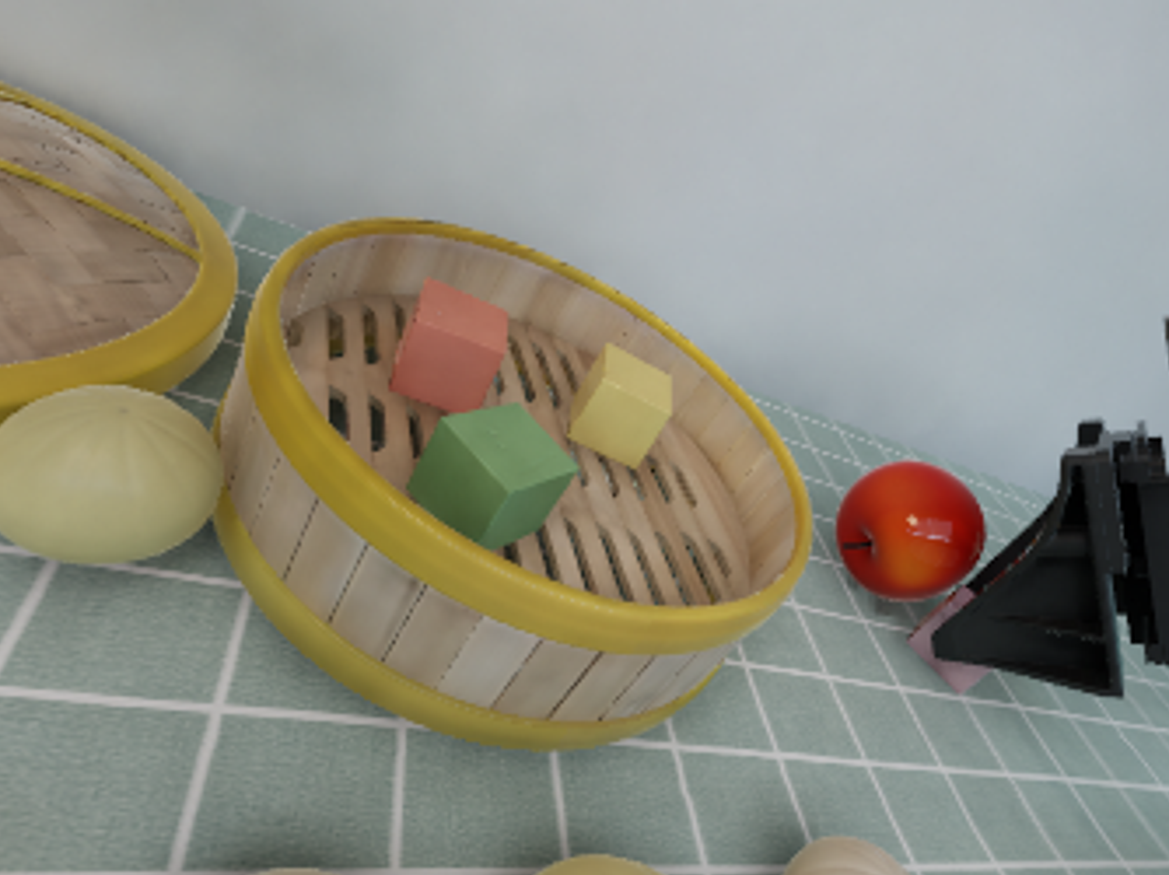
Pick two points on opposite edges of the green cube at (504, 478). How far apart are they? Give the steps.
Actual span ≈ 4.7 cm
Edges: (434, 432), (552, 510)
Span in pixels = √((552 - 434)² + (510 - 432)²) = 141 px
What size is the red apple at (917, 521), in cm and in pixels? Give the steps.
Actual span ≈ 7.5 cm
Edges: (857, 582), (960, 479)
Span in pixels = √((960 - 857)² + (582 - 479)²) = 146 px
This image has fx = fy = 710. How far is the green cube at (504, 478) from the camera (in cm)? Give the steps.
Distance from the camera = focal length · actual span / span in pixels = 710 · 4.7 / 141 = 23.7 cm
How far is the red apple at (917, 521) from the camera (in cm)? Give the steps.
Distance from the camera = focal length · actual span / span in pixels = 710 · 7.5 / 146 = 36.5 cm
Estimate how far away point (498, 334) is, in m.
0.275
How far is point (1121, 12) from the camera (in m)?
0.414
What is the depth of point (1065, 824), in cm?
32.6
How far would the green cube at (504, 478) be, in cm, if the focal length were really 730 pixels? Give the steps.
Distance from the camera = focal length · actual span / span in pixels = 730 · 4.7 / 141 = 24.3 cm
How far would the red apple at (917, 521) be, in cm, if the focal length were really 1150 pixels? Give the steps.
Distance from the camera = focal length · actual span / span in pixels = 1150 · 7.5 / 146 = 59.1 cm
